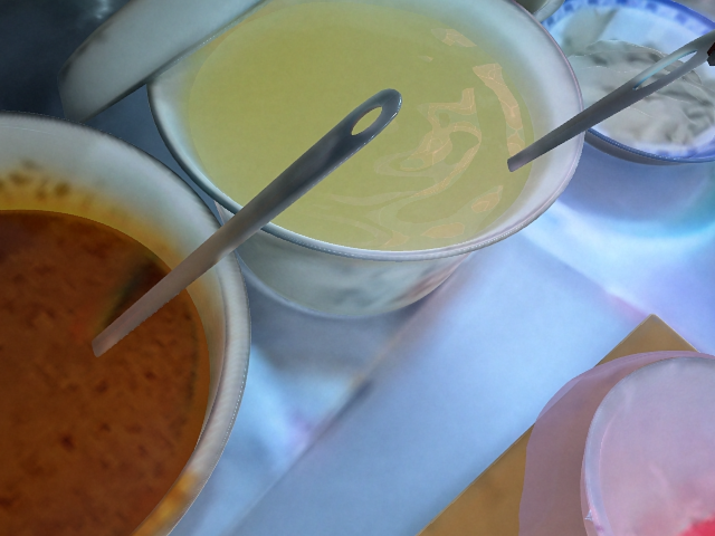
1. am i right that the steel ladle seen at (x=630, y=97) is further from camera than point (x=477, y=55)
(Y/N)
N.
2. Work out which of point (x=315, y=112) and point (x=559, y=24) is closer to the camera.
The nearer one is point (x=315, y=112).
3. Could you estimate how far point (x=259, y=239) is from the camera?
Somewhere near 36.0 centimetres.
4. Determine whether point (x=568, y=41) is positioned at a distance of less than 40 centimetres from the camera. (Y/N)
N.
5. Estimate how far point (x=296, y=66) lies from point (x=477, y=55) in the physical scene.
That's roughly 11.0 centimetres.
